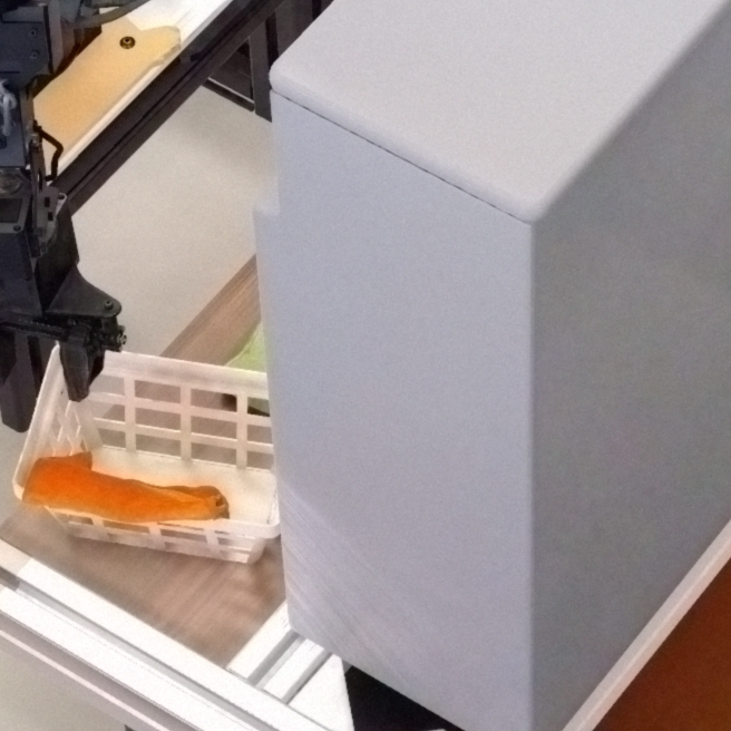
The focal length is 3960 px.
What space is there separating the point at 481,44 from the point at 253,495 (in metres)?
0.505

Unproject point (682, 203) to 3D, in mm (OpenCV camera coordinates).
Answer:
(144, -74, 1799)

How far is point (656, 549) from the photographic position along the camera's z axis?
78.92 inches

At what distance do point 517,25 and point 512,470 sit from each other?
0.215 metres

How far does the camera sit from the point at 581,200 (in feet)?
5.545

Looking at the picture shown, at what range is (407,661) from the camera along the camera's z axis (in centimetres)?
199.8

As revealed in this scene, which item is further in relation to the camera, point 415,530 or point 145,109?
point 145,109

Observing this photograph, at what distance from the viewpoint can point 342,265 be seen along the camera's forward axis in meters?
1.770

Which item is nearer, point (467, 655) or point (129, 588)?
point (467, 655)

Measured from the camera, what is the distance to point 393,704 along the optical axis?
2077mm

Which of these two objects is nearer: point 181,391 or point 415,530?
point 415,530

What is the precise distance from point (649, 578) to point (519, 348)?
32.1 cm

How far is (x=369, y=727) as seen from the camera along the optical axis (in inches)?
81.47

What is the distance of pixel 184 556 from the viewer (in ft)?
6.995

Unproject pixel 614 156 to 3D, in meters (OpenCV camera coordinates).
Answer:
(0.107, -0.090, 1.700)

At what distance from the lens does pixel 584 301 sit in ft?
5.743

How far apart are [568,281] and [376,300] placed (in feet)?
0.322
